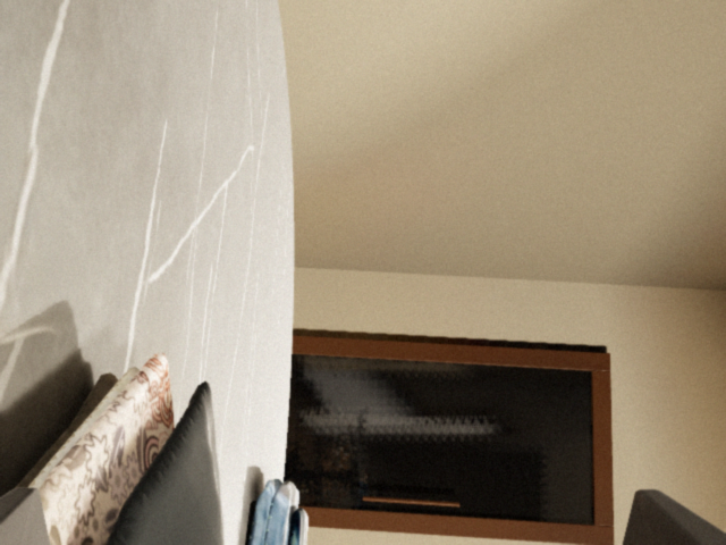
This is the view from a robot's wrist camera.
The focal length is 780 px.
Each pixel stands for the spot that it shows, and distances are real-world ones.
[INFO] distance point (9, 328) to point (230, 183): 0.489 m.
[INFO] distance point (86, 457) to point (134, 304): 0.210 m.
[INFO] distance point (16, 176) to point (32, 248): 0.038 m.
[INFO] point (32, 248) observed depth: 0.382 m.
